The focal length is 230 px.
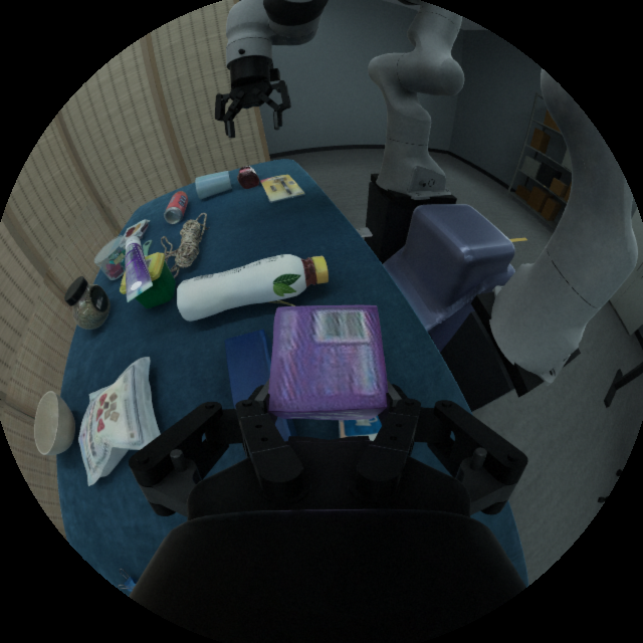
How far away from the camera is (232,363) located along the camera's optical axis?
0.244 meters

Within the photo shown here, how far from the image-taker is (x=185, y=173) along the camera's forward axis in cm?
88.8

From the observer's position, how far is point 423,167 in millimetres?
448

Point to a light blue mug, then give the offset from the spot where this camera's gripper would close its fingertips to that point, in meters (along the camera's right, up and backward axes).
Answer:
(220, 184), offset (-0.312, 0.465, -0.426)

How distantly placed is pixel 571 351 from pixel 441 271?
31.4 centimetres

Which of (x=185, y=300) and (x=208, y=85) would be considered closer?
(x=185, y=300)

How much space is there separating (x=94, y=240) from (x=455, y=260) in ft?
4.960

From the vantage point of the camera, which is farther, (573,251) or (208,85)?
(208,85)

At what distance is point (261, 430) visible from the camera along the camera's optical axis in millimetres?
74

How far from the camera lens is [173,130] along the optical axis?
675 mm

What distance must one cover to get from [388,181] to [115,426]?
72.7cm

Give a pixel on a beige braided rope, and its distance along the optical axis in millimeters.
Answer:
(188,251), 382 millimeters

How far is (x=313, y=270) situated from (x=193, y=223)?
35.1 centimetres

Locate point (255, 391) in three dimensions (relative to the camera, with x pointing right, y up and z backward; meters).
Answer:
(-0.040, -0.043, -0.133)

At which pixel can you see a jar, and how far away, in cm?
(87,312), 28.8 cm

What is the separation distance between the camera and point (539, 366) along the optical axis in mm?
215

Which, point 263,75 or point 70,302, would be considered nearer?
point 263,75

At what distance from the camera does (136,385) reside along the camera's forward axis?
0.759ft

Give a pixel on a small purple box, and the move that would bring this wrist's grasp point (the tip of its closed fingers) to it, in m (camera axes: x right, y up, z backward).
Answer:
(336, 345), offset (0.004, 0.033, 0.012)

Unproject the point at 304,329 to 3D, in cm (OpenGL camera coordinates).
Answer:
(-1.0, -0.5, -14.3)

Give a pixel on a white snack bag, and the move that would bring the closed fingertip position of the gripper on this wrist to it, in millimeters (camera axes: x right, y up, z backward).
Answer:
[127,413], offset (-243, -65, -50)

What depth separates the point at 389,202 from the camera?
0.522 meters

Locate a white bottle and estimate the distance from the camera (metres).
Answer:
(289, 283), 0.300 metres
